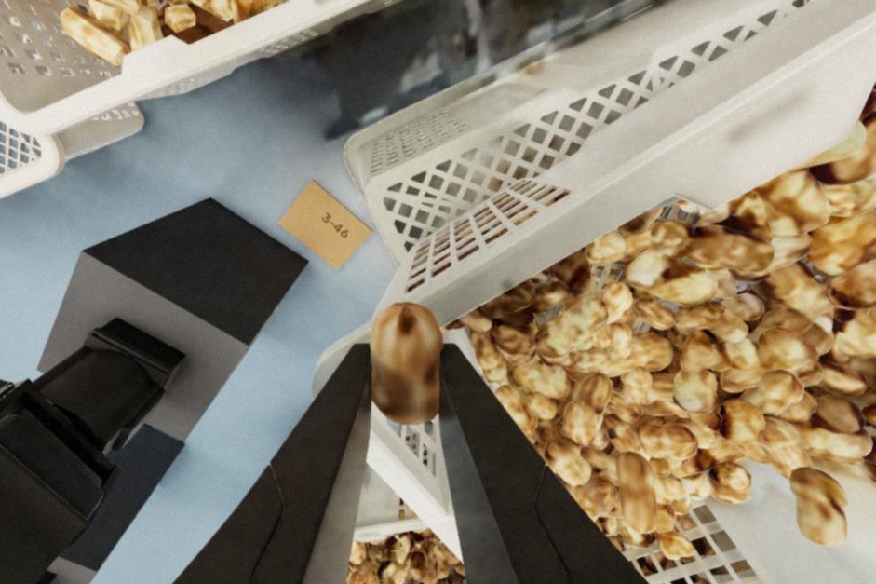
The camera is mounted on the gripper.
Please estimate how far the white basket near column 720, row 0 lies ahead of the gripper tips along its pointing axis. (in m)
0.253 m
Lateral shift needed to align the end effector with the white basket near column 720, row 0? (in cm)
22.4 cm to the right
